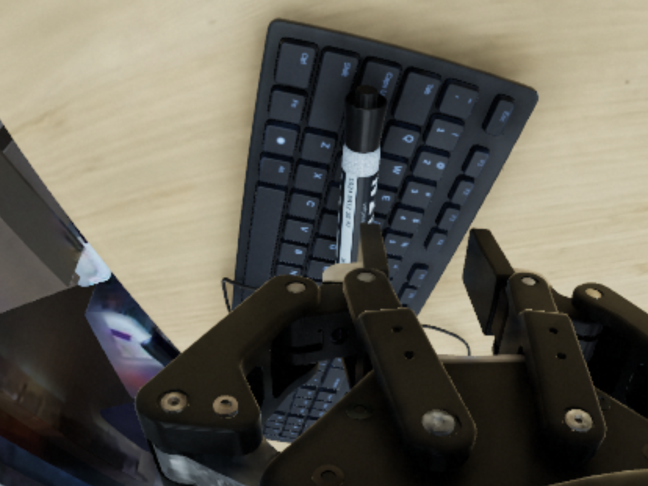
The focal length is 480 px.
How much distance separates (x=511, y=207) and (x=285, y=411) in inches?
11.55

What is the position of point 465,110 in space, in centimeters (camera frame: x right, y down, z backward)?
(6.4, -6.1, -20.8)

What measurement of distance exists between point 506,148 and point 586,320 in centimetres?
12.8

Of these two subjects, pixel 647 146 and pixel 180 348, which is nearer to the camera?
pixel 647 146

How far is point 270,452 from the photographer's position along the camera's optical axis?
0.272 feet

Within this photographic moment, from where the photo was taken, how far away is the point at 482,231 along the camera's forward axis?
6.41 inches

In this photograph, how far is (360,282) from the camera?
0.404 feet

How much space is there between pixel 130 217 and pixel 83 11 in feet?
0.455

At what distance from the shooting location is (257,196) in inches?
10.02

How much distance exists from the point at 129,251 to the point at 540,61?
0.935 ft

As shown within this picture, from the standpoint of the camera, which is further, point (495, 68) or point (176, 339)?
point (176, 339)

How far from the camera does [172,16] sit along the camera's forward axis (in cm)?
20.5

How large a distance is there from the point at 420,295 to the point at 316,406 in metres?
0.179

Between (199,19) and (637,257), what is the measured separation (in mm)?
327

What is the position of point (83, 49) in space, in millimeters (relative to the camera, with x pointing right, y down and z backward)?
(-124, -100, -216)

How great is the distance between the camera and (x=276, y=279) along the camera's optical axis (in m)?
0.124

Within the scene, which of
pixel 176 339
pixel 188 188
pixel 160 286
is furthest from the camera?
pixel 176 339

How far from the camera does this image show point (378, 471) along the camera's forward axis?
72mm

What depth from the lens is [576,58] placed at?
0.207m

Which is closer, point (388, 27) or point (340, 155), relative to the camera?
point (388, 27)

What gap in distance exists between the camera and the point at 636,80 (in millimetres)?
210

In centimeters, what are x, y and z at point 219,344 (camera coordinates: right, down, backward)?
(-2.2, 2.1, -9.9)

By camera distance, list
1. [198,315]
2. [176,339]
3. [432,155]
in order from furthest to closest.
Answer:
[176,339]
[198,315]
[432,155]
